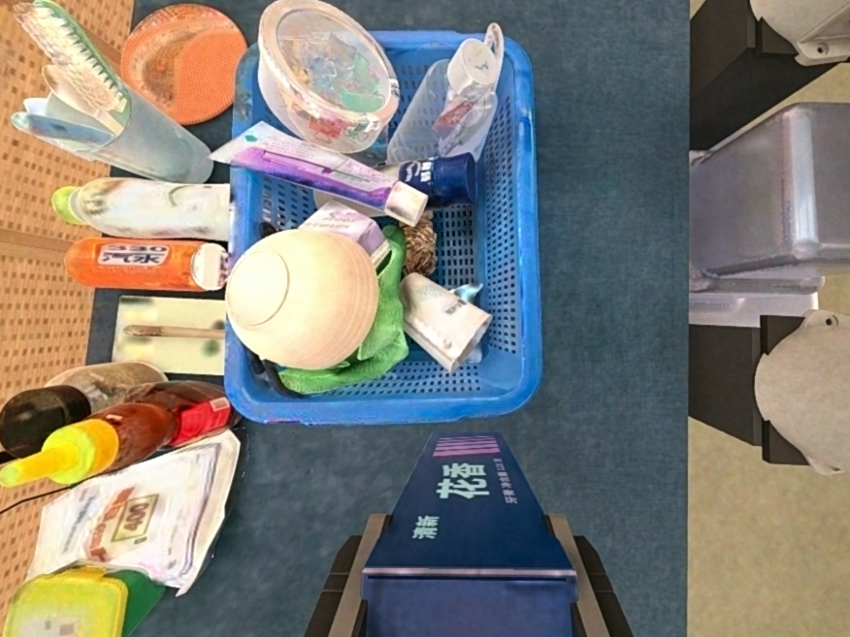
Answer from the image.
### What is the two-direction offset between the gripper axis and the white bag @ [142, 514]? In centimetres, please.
Move 33.3 cm left and 18.6 cm down.

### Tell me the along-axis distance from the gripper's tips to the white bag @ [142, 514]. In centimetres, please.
About 18.6 cm.

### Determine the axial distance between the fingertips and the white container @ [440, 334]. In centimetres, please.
It's 19.2 cm.

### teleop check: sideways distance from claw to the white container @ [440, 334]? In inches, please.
Estimate: 0.9 in left.

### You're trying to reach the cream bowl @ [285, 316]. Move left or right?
The cream bowl @ [285, 316]? left.

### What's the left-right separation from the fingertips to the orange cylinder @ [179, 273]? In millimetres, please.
It comes to 295 mm left.

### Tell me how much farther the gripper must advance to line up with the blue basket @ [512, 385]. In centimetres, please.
16.7 cm more.

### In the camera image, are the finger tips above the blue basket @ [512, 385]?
No.

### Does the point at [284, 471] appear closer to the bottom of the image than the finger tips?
No.

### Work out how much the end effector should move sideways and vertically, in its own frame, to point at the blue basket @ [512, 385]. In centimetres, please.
Go 4.2 cm right and 3.2 cm down.

